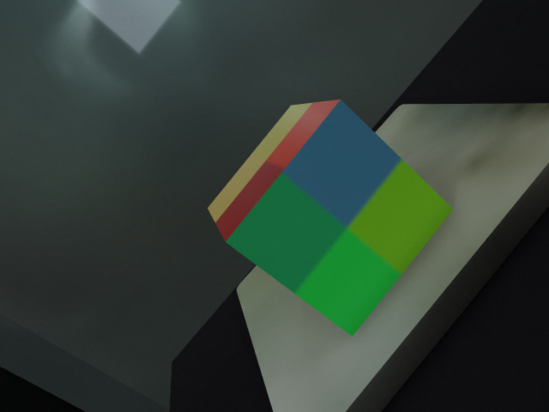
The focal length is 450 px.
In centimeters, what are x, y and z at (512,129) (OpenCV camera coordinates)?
(7.3, -2.3, 13.6)

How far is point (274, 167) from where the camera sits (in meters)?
0.128

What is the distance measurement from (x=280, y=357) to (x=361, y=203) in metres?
0.066

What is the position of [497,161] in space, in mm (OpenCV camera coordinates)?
(66, -13, 132)

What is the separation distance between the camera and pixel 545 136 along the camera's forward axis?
122 millimetres

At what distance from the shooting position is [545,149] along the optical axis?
0.391 feet

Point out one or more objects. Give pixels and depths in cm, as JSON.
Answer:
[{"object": "multicoloured toy", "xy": [352, 201], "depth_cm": 12.6}]

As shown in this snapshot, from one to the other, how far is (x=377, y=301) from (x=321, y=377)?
0.028 meters

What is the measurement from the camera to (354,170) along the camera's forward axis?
124 millimetres

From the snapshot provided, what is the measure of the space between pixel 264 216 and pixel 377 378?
51mm

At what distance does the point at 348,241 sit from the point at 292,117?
4.8cm

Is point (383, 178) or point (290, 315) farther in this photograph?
point (290, 315)

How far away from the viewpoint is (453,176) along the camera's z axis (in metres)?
0.145

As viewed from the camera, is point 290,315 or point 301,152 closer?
point 301,152

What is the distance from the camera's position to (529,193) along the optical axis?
0.378 ft

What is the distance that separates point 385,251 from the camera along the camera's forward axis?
13.1cm

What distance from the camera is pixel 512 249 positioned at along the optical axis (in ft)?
0.385
